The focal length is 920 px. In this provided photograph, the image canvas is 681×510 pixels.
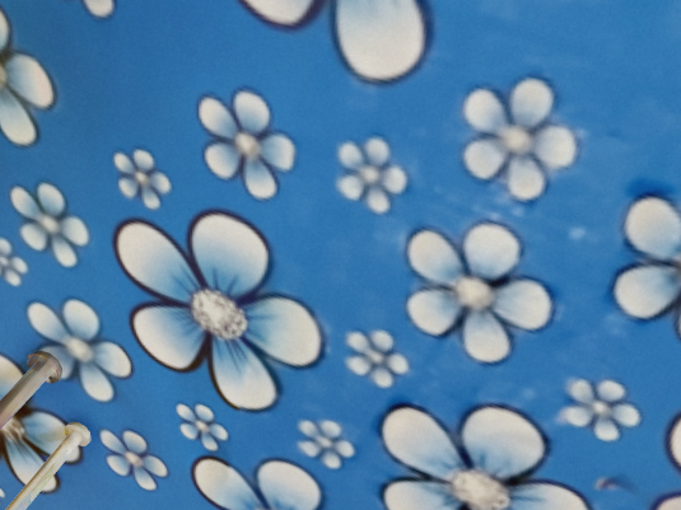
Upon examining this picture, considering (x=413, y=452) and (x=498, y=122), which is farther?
(x=413, y=452)

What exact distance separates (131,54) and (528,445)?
0.422 feet

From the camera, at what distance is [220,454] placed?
0.269 metres

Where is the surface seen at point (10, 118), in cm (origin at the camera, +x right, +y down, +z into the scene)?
(-8.0, -3.3, 22.4)

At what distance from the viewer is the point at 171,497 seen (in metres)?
0.291

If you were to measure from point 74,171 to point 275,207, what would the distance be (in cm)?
5.4

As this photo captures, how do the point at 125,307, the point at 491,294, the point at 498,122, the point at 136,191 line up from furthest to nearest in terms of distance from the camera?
the point at 125,307 → the point at 136,191 → the point at 491,294 → the point at 498,122

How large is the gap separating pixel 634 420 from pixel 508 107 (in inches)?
3.10

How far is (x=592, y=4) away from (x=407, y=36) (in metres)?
0.034

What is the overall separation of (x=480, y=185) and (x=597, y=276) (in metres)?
0.030

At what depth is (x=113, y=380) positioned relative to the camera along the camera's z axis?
0.879 ft

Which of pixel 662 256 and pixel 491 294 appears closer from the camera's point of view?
pixel 662 256

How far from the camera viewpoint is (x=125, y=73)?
20.3cm

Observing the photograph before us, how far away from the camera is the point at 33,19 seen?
0.670 ft

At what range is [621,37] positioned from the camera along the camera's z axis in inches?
6.29

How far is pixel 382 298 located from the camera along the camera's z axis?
0.212 meters

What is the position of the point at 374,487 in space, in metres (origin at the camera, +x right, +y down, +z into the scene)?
(0.009, 0.063, 0.251)

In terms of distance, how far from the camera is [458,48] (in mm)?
172

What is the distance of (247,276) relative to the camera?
0.224 m

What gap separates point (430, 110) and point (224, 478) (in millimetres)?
144

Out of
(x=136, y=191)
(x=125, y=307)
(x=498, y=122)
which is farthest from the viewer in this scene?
(x=125, y=307)

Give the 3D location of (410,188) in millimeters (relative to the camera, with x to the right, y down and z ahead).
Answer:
(15, -14, 193)

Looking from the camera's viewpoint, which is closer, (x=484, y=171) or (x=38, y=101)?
(x=484, y=171)
